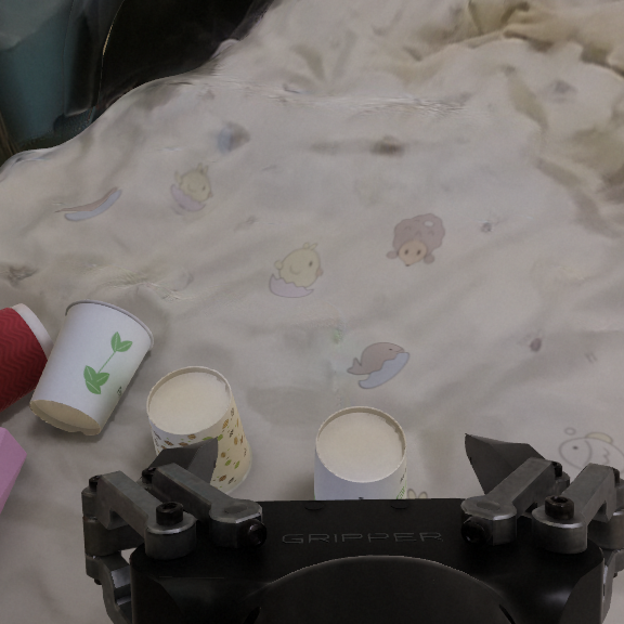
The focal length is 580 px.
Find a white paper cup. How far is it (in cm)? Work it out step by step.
Location: (103, 348)
Opposite edges: (68, 432), (117, 306)
Size in pixels = sqrt((117 - 68)^2 + (432 - 306)^2) = 135 px
True size: about 10.2 cm
Distance from the camera = focal length * true size / size in pixels = 580 * 10.2 / 135 = 43.8 cm
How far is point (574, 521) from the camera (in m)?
0.111
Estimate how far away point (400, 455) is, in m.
0.328
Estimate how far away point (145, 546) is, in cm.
11.3
